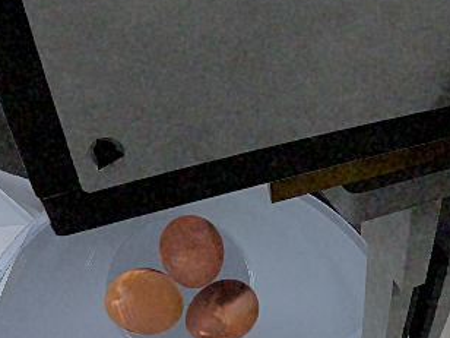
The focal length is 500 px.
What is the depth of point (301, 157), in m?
0.064
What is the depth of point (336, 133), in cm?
6.3
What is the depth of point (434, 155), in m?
0.073
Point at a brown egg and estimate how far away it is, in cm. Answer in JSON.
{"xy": [203, 253], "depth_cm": 29.8}
